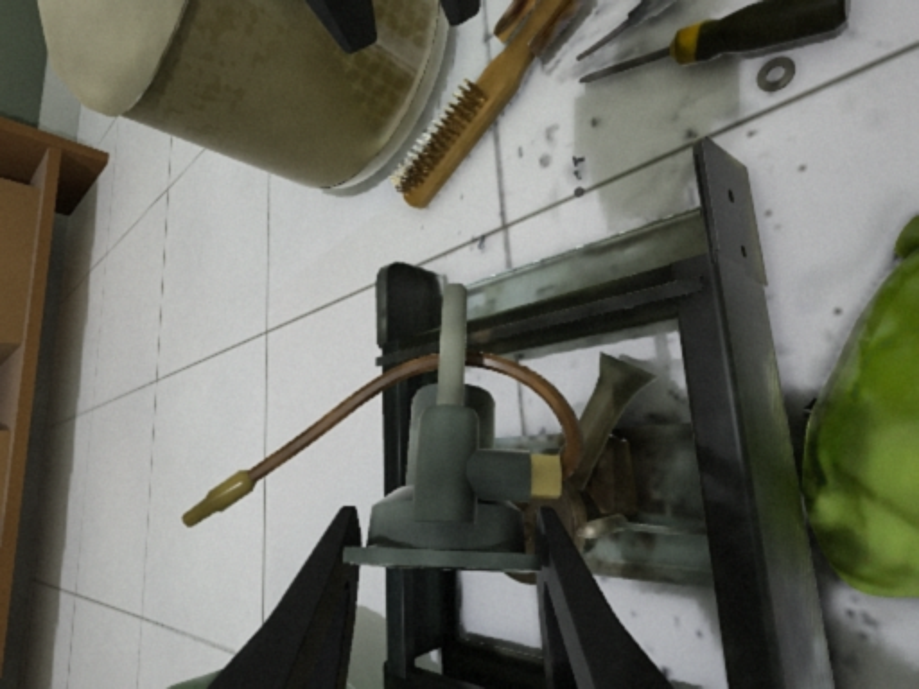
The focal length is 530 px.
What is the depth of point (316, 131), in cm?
47.8
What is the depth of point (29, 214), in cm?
130.2
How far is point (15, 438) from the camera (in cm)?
116.4
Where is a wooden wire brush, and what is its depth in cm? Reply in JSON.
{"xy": [472, 110], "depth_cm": 47.3}
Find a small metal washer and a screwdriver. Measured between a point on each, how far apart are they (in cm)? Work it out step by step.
Small metal washer: at (761, 76), depth ≈ 32.3 cm
Screwdriver: at (643, 11), depth ≈ 37.3 cm
Gap across the image ≈ 8.9 cm
Depth gap = 37.3 - 32.3 = 5.0 cm
Distance = √(gap across the image² + depth gap²) = √(8.9² + 5.0²) = 10.2 cm
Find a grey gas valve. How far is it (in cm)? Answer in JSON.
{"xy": [462, 478], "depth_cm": 10.4}
